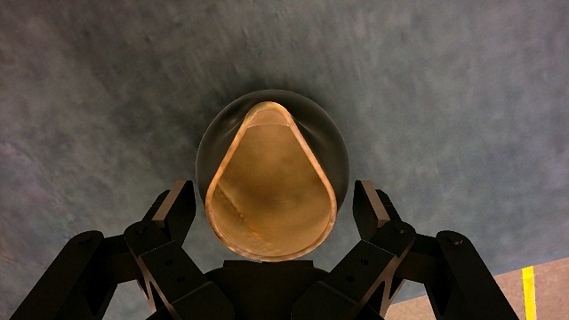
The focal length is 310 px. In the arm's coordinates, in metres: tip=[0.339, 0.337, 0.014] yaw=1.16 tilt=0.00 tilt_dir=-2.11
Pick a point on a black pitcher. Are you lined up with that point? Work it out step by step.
Black pitcher: pixel (269, 152)
Spot straight below the gripper: (276, 159)
Offset right in the picture ≈ -0.004 m
Offset up in the picture ≈ 0.005 m
Picture right, in the arm's axes = (cos(yaw), sin(yaw)) = (cos(1.16), sin(1.16)) = (0.399, 0.917)
Picture up, in the arm's axes = (-sin(yaw), cos(yaw)) = (-0.917, 0.399)
Move = offset right × picture right + offset up × picture up = -0.004 × (0.399, 0.917) + 0.005 × (-0.917, 0.399) = (-0.006, -0.002) m
Target = tip + move = (0.339, 0.337) + (-0.006, -0.002) = (0.333, 0.335) m
Length of the move = √((-0.006)² + (-0.002)²) = 0.006 m
Lined up (within 0.02 m)? 0.006 < 0.02, so yes
